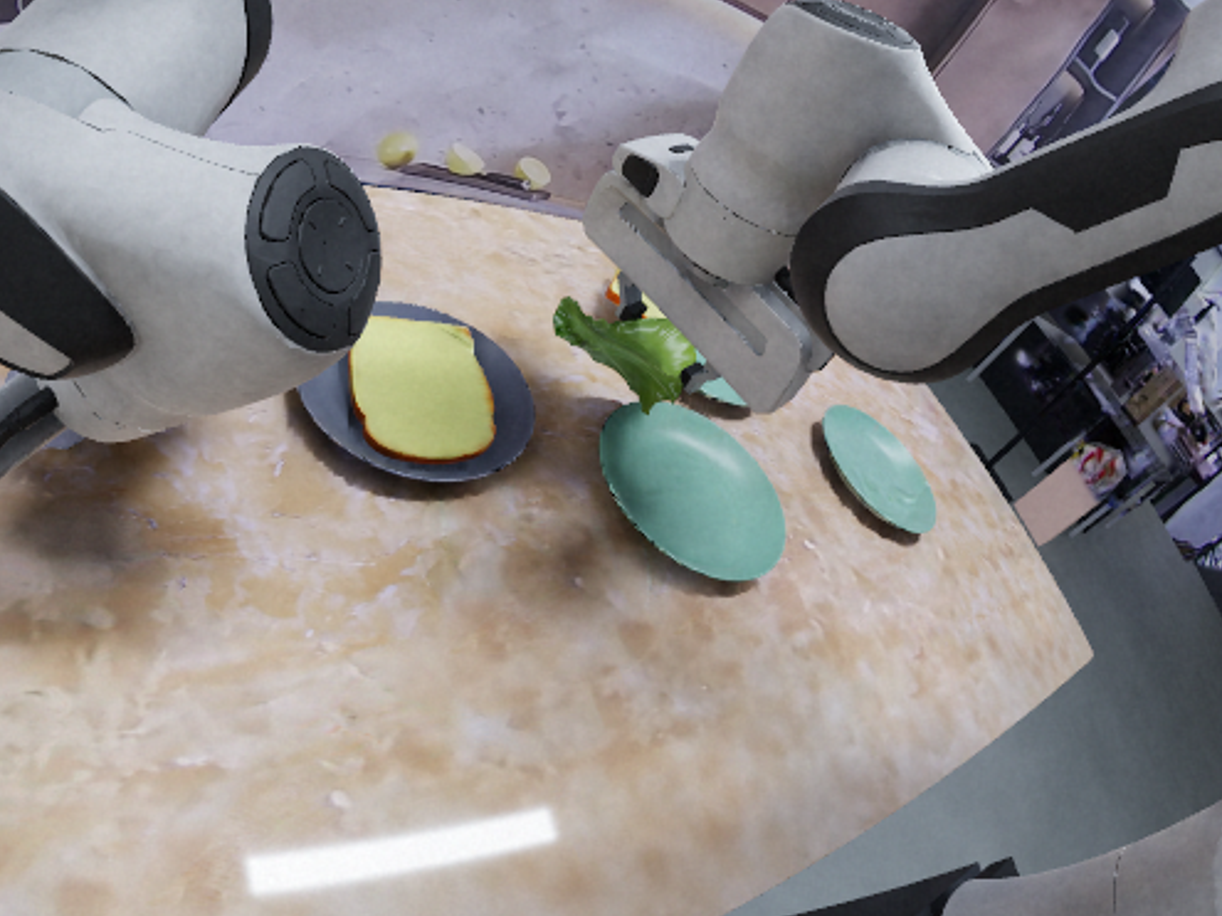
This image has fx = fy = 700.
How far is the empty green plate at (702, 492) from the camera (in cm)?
55.9
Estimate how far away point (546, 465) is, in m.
0.520
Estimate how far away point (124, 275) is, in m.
0.173
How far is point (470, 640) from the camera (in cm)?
41.0
